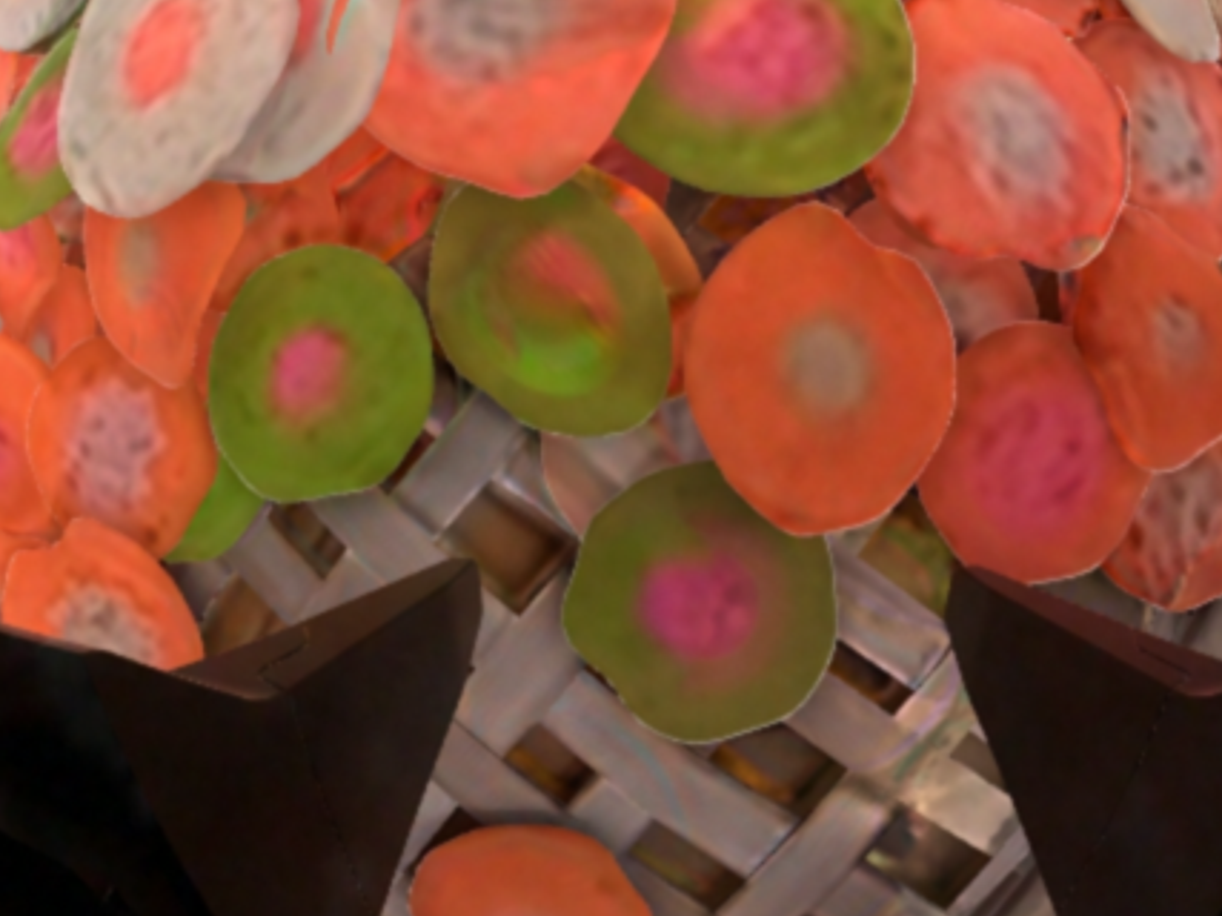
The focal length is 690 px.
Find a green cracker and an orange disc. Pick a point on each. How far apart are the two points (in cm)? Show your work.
Green cracker: pixel (665, 588), depth ≈ 15.0 cm
Orange disc: pixel (997, 476), depth ≈ 14.7 cm
Difference in the image plane ≈ 8.0 cm
Depth difference = 15.0 - 14.7 = 0.3 cm
Total distance = √(difference in the image plane² + depth difference²) = √(8.0² + 0.3²) = 8.0 cm
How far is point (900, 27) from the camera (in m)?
0.116
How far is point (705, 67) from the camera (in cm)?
11.6
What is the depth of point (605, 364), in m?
0.141
